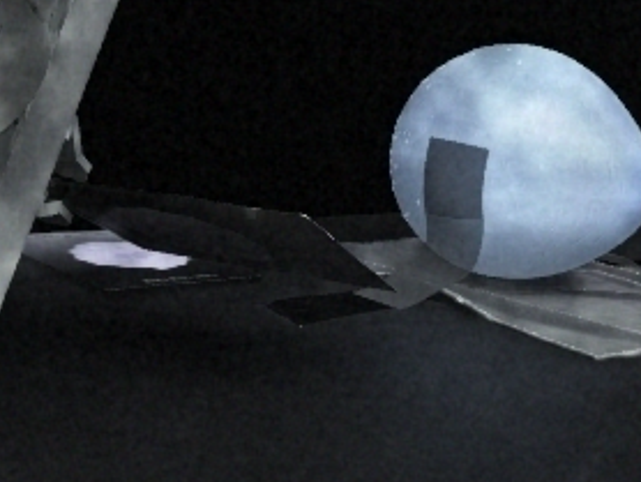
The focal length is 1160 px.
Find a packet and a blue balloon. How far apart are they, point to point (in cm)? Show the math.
Packet: pixel (127, 220), depth ≈ 61.8 cm
Blue balloon: pixel (554, 160), depth ≈ 80.9 cm
Difference across the image ≈ 26.6 cm
Depth difference = 80.9 − 61.8 = 19.1 cm
Total distance = √(difference across the image² + depth difference²) = √(26.6² + 19.1²) = 32.7 cm
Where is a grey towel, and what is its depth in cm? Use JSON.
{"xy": [612, 328], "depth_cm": 77.1}
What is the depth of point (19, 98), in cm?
46.8
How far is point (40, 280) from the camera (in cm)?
77.4
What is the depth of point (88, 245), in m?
0.86
